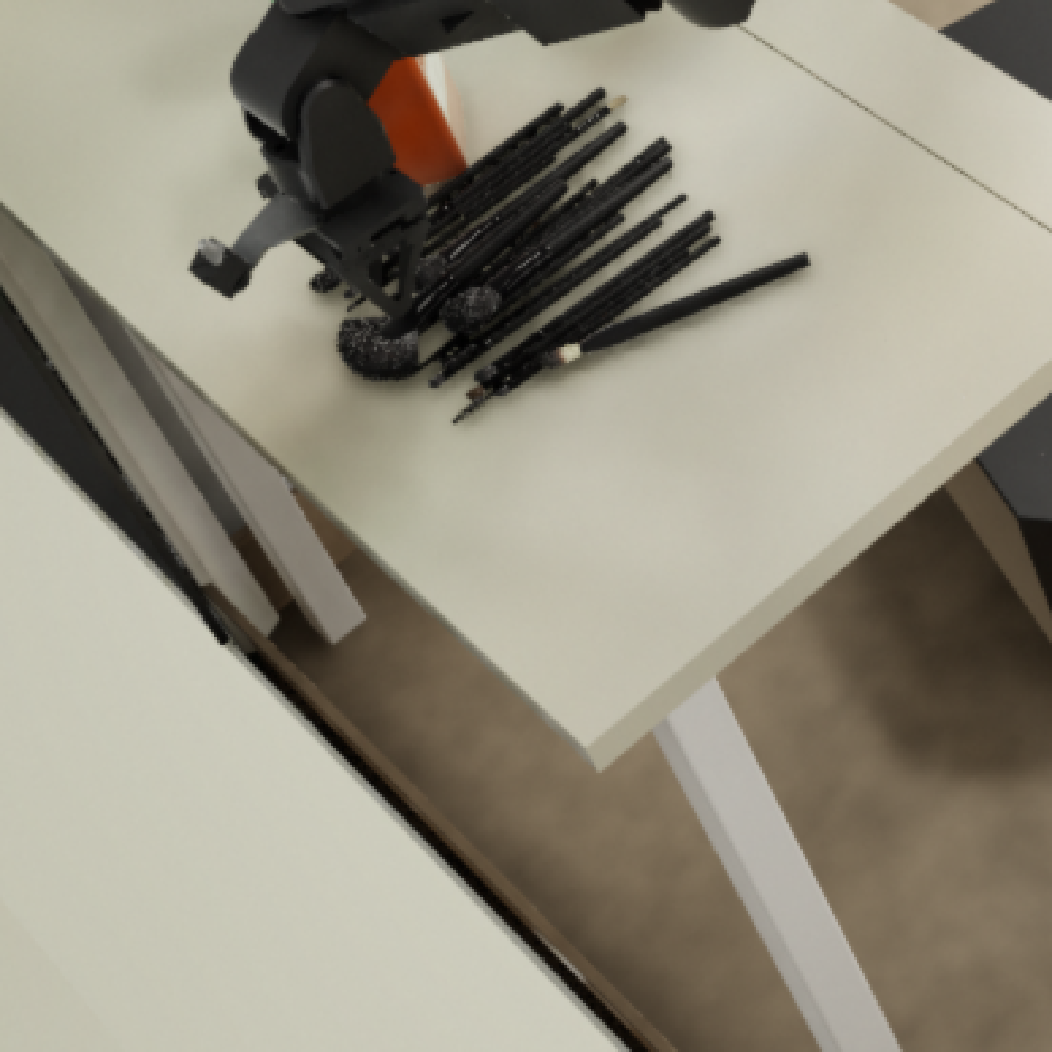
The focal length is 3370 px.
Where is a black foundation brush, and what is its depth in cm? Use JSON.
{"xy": [719, 291], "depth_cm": 210.5}
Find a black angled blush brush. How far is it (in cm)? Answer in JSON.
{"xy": [467, 242], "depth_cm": 219.0}
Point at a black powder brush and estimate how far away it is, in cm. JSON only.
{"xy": [462, 310], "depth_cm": 213.8}
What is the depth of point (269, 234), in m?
2.056
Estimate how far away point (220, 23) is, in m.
2.441
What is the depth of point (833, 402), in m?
2.031
